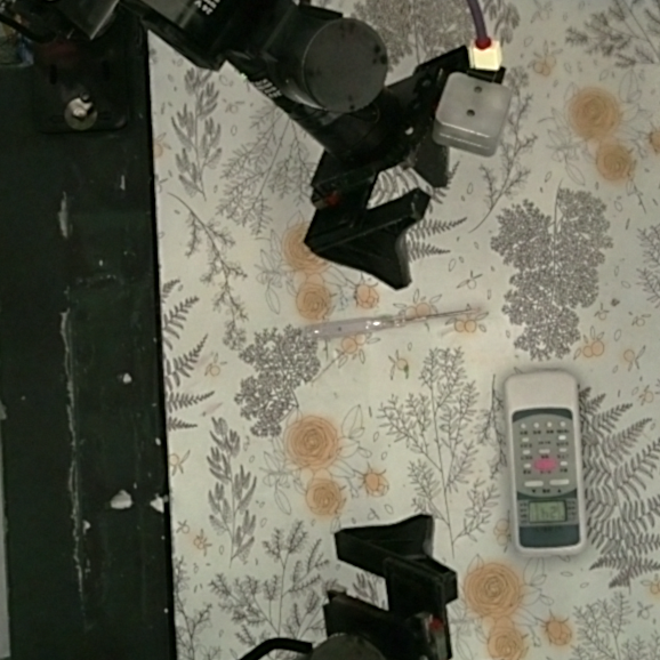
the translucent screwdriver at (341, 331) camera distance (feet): 6.2
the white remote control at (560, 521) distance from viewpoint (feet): 6.1
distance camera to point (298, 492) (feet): 6.2
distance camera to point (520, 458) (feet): 6.1
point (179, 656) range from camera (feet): 6.2
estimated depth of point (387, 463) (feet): 6.2
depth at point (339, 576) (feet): 6.2
